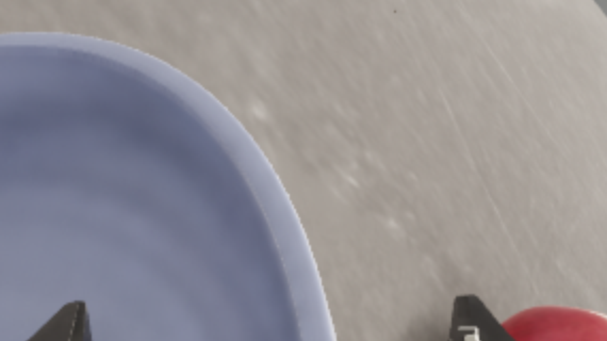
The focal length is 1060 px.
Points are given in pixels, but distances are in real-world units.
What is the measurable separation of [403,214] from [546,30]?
1.085ft

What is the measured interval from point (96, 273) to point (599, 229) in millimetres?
549

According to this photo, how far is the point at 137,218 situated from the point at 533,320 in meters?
0.305

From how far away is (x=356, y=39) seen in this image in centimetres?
56.6

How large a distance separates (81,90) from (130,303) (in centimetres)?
3.4

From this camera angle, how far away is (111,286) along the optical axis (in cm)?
15.7

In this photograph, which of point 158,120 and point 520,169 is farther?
point 520,169

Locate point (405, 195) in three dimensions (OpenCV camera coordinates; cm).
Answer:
(5.0, 1.2, 51.8)

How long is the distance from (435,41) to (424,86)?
0.052 metres

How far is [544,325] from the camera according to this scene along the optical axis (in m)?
0.429

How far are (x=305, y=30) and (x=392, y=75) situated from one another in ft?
0.216

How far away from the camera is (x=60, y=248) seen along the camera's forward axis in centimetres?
16.8

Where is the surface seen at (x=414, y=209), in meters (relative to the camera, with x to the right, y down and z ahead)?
(0.054, 0.019, 0.516)

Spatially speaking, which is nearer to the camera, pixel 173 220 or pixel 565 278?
pixel 173 220

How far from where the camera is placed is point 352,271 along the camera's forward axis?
45.3cm

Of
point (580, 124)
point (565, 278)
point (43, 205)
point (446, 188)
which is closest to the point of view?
point (43, 205)

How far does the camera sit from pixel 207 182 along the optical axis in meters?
0.143

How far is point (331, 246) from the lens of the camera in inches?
17.79

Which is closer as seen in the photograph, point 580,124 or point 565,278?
point 565,278

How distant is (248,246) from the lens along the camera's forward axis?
0.443 ft

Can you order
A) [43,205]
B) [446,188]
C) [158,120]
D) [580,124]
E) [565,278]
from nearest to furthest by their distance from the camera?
1. [158,120]
2. [43,205]
3. [446,188]
4. [565,278]
5. [580,124]

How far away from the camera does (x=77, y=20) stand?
1.349 feet

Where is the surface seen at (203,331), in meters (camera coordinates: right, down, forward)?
(-0.013, 0.021, 0.141)
